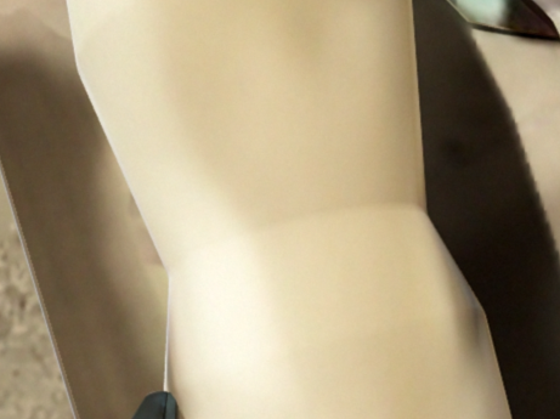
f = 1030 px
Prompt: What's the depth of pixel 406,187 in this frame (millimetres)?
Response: approximately 101 millimeters

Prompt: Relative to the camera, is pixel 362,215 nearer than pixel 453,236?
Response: yes

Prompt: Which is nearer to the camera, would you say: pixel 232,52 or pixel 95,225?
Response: pixel 232,52

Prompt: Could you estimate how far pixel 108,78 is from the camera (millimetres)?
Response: approximately 103 millimeters

